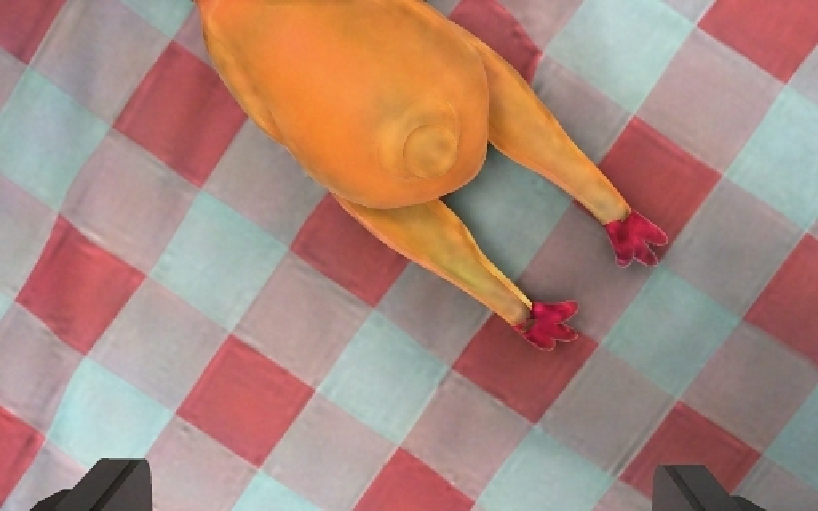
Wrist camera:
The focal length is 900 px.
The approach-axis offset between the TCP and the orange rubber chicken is 5.6 inches.
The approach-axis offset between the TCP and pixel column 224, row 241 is 8.0 inches.
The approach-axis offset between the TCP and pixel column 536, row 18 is 8.0 inches.
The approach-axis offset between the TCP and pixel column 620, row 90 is 8.0 inches.
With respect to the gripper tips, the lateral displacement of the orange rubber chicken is 0.3 inches to the left.
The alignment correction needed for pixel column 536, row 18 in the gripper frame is 1.8 inches to the right and 3.9 inches up.
